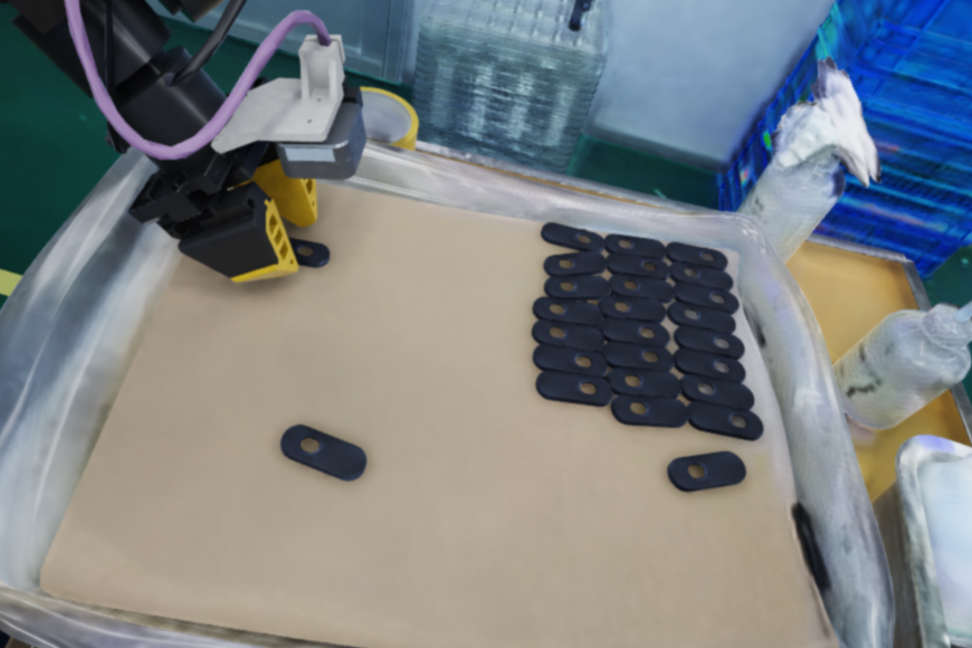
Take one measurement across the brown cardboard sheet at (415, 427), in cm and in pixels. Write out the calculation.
Actual size: about 40.2 cm
Edges: (124, 381), (795, 489)
Apparent size = sqrt((795 - 124)^2 + (489 - 381)^2) = 680 px
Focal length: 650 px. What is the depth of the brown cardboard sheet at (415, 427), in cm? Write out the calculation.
Depth = focal length * actual size / apparent size = 650 * 40.2 / 680 = 38.4 cm
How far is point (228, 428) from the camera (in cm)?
36.7
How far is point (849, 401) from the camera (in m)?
0.503
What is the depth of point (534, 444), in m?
0.389
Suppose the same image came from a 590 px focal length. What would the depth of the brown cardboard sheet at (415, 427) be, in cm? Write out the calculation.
Depth = focal length * actual size / apparent size = 590 * 40.2 / 680 = 34.9 cm
